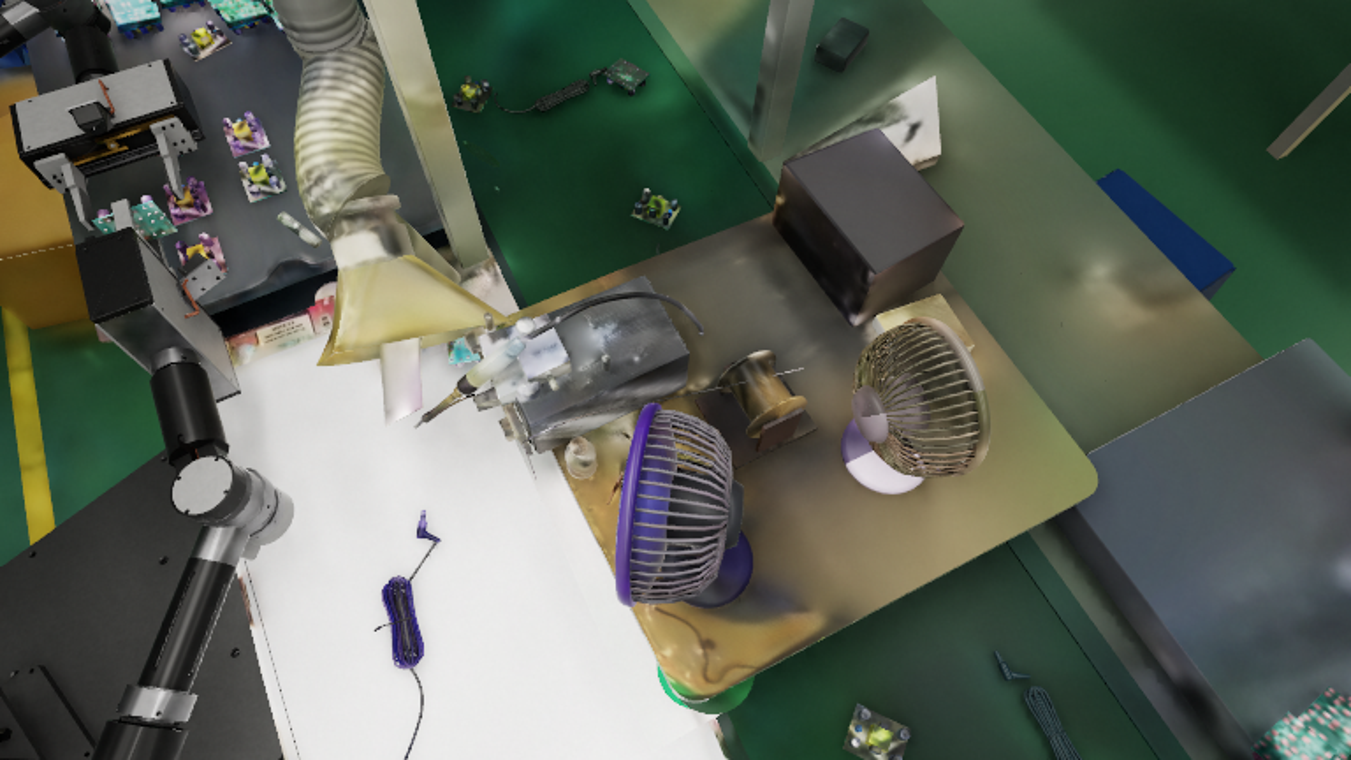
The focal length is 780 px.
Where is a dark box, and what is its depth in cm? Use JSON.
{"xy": [831, 211], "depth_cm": 77.0}
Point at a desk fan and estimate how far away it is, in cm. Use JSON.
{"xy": [885, 435], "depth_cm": 66.7}
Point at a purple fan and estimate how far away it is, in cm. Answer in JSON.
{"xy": [686, 507], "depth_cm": 55.5}
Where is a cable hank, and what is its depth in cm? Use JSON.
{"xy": [1052, 723], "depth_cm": 71.7}
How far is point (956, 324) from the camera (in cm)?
80.6
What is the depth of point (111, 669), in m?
1.068
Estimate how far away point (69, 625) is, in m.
1.093
